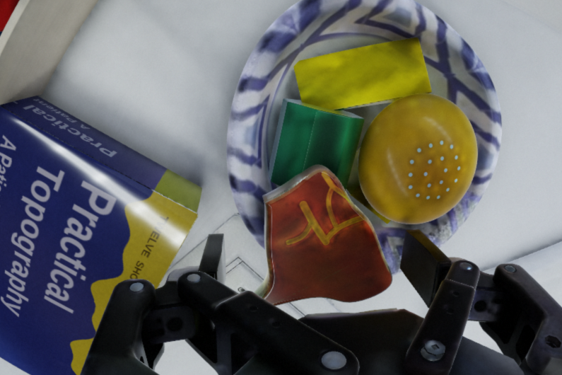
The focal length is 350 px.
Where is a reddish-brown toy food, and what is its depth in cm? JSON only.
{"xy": [330, 254], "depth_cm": 16.1}
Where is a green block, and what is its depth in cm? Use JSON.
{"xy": [319, 141], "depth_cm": 15.0}
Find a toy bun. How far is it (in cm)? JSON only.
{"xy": [434, 144], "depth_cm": 14.2}
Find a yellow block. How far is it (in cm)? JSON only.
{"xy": [387, 76], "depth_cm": 15.2}
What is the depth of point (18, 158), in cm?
14.4
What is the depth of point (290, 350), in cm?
7.3
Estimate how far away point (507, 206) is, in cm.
21.6
